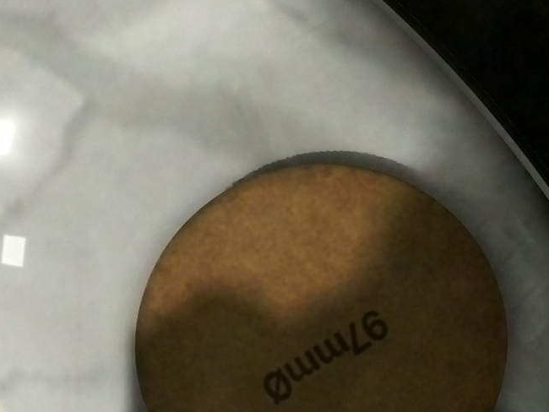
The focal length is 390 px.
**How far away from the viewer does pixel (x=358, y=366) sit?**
About 0.089 m.

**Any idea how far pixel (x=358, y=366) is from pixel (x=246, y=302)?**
About 0.032 m.

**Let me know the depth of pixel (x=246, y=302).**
About 0.093 m.

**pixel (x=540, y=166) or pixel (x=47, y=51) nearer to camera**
Pixel (x=540, y=166).

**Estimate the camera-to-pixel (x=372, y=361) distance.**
About 0.089 m.

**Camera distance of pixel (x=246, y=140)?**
About 0.113 m.

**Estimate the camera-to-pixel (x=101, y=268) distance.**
About 0.108 m.

